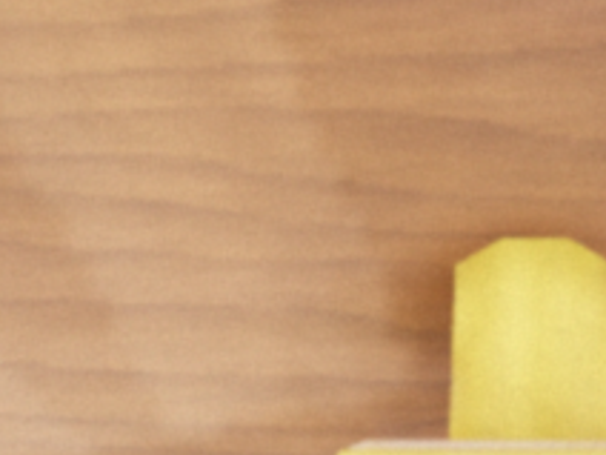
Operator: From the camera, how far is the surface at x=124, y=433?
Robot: Its depth is about 4 in.
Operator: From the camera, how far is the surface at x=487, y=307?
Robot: Its depth is about 3 in.
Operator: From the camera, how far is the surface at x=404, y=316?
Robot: Its depth is about 3 in.
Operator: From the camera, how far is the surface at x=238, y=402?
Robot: Its depth is about 4 in.
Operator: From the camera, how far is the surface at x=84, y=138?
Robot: Its depth is about 3 in.
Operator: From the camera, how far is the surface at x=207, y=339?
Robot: Its depth is about 3 in.
